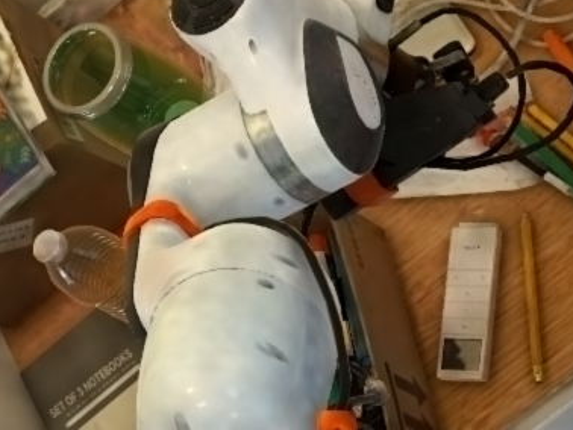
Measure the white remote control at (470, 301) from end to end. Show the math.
Actual span ~ 13.5 cm
Edge pixels: (462, 381), (478, 222)
Span in pixels = sqrt((478 - 462)**2 + (381 - 222)**2) = 160 px
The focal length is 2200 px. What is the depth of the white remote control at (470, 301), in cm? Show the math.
Depth = focal length * actual span / span in pixels = 2200 * 13.5 / 160 = 185.6 cm
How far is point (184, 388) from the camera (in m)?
1.18
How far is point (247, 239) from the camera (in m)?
1.28
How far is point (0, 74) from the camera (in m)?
2.00
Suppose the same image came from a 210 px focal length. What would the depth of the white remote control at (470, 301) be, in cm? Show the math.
Depth = focal length * actual span / span in pixels = 210 * 13.5 / 160 = 17.7 cm
